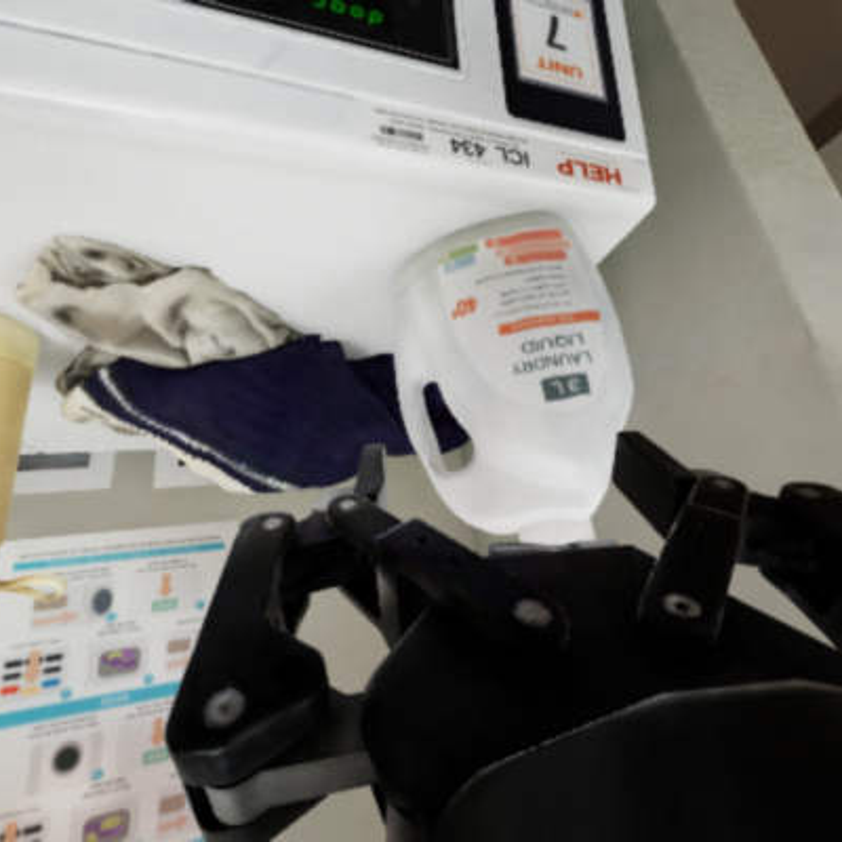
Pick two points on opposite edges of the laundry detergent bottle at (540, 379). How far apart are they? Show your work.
Actual size: about 18.0 cm
Opposite edges: (400, 407), (629, 362)
Size in the image = sqrt((629 - 400)^2 + (407 - 362)^2) = 233 px
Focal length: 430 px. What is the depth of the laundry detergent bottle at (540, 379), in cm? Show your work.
Depth = focal length * actual size / size in the image = 430 * 18.0 / 233 = 33.2 cm
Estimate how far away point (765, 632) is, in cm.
7.5
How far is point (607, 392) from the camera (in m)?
0.30
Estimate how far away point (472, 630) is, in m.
0.08
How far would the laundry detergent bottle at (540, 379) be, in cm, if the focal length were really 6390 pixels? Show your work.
Depth = focal length * actual size / size in the image = 6390 * 18.0 / 233 = 493.6 cm
